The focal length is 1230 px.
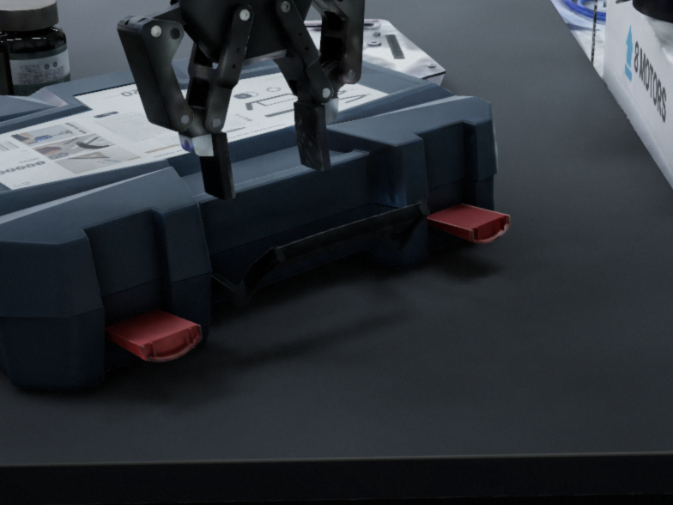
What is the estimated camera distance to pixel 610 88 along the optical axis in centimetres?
125.6

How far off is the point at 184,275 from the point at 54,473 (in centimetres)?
13.6

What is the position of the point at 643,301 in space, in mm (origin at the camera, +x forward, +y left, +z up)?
(768, -193, -31)

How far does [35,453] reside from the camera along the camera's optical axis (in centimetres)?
63.2

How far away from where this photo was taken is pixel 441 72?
3.815ft

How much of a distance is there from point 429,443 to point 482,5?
97.4 cm

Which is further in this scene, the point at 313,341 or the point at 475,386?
the point at 313,341

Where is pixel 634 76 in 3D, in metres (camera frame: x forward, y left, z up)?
(1.136, -0.279, 0.164)

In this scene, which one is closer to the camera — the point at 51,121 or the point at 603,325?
the point at 603,325

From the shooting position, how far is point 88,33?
1414 millimetres

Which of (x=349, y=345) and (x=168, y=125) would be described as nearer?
(x=168, y=125)

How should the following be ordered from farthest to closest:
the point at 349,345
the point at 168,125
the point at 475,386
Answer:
the point at 349,345 > the point at 475,386 > the point at 168,125

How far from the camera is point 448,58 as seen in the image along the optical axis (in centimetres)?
128.8

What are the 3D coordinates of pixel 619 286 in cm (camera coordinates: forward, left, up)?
(78.7, -18.2, -2.2)

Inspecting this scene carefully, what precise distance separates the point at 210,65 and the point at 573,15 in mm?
967

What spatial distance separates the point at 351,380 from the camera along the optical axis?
68.8cm

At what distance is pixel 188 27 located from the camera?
25.14 inches

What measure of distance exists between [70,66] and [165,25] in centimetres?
71.0

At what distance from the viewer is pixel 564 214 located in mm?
898

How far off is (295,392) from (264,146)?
0.194 meters

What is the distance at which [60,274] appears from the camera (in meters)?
0.655

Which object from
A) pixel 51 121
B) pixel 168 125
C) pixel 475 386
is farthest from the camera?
pixel 51 121

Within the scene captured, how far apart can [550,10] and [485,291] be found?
776 mm
